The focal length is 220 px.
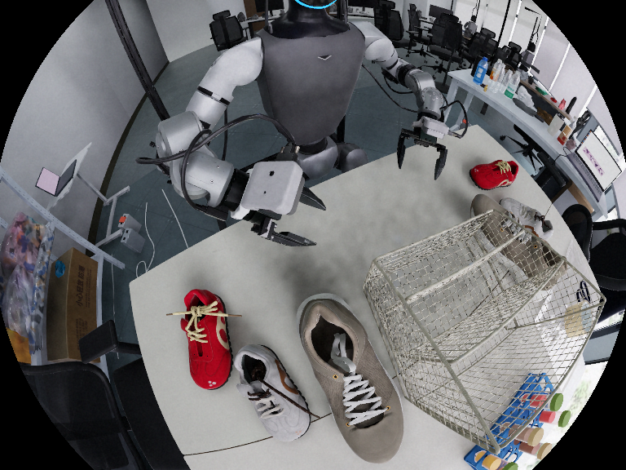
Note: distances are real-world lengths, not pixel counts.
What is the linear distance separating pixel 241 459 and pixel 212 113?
58.7 cm

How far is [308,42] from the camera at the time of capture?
0.265 meters

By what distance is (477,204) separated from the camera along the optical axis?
360 mm

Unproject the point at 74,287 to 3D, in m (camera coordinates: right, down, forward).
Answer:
(-1.381, 0.305, 0.714)

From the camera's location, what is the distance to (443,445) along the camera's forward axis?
211mm

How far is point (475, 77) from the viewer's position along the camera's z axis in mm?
877

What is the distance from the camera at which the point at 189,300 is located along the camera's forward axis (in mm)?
307

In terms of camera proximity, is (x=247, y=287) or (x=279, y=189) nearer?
(x=279, y=189)

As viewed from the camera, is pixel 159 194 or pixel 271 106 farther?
pixel 159 194

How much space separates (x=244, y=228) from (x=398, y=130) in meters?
1.846

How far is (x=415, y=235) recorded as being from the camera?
40.5cm

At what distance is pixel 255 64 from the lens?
0.270 metres

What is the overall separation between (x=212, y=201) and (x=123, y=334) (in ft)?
5.308

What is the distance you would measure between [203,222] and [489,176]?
154.3 cm

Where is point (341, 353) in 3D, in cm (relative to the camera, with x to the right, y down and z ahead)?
(3.4, 14.0, 23.5)

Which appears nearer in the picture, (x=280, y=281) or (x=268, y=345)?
(x=268, y=345)

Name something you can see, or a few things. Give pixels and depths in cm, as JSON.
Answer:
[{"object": "small grey shoe", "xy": [284, 419], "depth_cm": 23.7}, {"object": "small red shoe", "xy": [495, 170], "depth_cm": 42.5}, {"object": "large grey brown shoe", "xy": [326, 335], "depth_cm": 29.1}, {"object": "wire basket", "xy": [481, 420], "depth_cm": 8.8}]

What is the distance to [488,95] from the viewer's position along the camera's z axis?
84.5cm
